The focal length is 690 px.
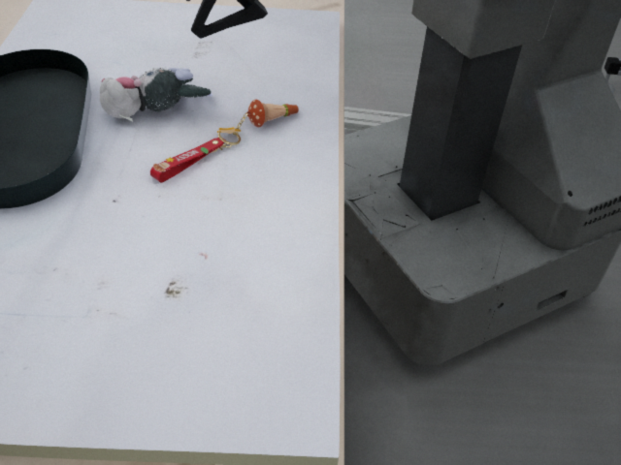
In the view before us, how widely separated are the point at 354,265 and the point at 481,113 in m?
0.41

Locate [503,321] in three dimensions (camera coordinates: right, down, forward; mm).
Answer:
(373, 172, 1338)

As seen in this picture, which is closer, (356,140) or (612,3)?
(612,3)

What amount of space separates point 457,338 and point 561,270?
0.24 metres

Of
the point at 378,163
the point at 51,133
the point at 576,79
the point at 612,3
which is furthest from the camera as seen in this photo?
the point at 378,163

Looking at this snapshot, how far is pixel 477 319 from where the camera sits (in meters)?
1.28

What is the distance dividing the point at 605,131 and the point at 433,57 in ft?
1.23

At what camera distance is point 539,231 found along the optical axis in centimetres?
129.6

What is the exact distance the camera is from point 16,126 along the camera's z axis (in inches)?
34.38

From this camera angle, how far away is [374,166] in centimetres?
144.7

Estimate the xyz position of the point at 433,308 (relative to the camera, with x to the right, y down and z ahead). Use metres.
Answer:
(0.214, 0.133, 1.205)

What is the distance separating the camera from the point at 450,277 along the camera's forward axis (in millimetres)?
1229

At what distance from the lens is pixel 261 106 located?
874 mm

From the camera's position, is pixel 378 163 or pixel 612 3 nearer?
pixel 612 3

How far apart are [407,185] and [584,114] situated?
353 mm

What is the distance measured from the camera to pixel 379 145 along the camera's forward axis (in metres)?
1.50

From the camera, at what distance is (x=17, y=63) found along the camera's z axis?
95.7 cm

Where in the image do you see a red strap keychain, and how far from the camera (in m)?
[259, 111], 0.874 m
